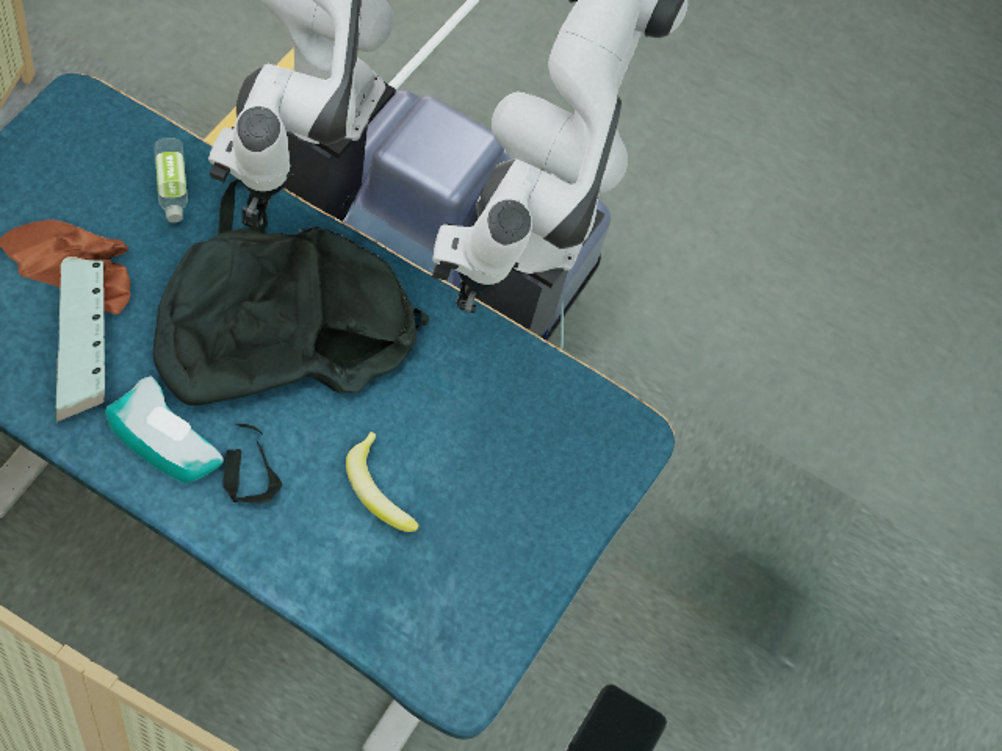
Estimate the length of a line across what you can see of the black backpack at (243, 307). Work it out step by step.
True span ≈ 41.9 cm
Edge pixels: (175, 269), (370, 380)
Span in pixels = √((370 − 175)² + (380 − 269)²) = 224 px
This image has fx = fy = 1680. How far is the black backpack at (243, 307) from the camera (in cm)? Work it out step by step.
Depth = focal length × true span / span in pixels = 1680 × 41.9 / 224 = 314.2 cm
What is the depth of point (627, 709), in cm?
143.5
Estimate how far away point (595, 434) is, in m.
3.11
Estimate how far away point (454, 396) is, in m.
3.11
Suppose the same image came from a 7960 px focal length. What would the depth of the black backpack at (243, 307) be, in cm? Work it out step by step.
Depth = focal length × true span / span in pixels = 7960 × 41.9 / 224 = 1488.9 cm
